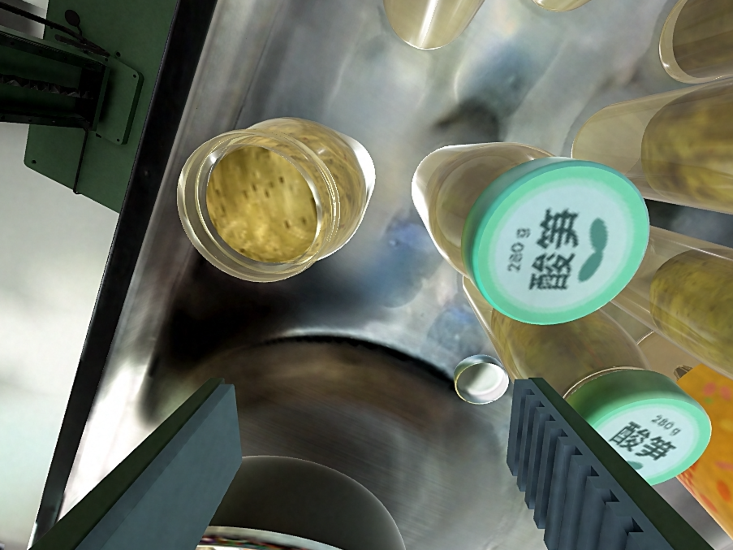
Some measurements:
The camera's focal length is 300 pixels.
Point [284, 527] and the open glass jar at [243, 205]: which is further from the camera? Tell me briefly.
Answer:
Point [284, 527] is the farther one.
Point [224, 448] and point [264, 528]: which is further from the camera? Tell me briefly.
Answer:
Point [264, 528] is the farther one.
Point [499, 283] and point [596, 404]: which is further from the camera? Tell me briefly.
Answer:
Point [596, 404] is the farther one.
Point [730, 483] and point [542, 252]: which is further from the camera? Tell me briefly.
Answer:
Point [730, 483] is the farther one.
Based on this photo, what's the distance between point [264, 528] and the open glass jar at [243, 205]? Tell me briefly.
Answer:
It comes to 28.2 centimeters.
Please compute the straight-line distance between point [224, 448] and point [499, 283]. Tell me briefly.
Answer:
The distance is about 8.3 centimeters.
